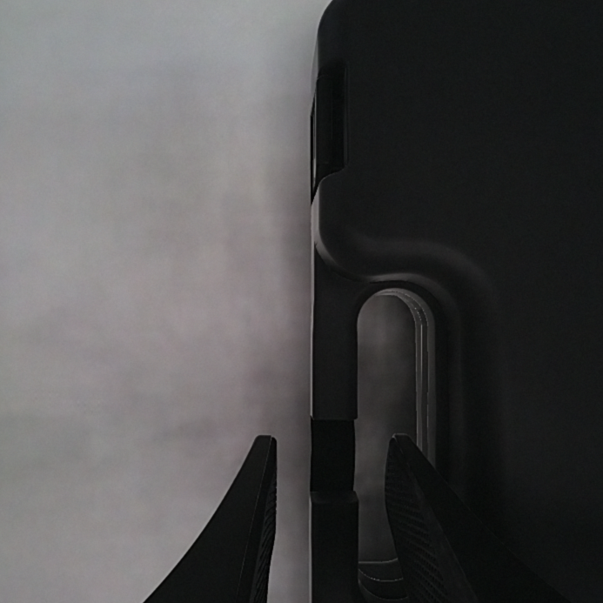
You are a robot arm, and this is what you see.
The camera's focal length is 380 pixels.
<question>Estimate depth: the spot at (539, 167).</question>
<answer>3.8 inches.</answer>
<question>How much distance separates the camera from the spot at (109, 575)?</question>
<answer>5.7 inches.</answer>
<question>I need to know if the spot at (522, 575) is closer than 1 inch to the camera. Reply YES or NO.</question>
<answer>NO.</answer>
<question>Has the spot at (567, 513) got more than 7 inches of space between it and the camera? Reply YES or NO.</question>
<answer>NO.</answer>
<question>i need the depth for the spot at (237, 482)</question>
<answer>3.5 inches.</answer>
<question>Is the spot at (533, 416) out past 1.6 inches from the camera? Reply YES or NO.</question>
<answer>YES.</answer>
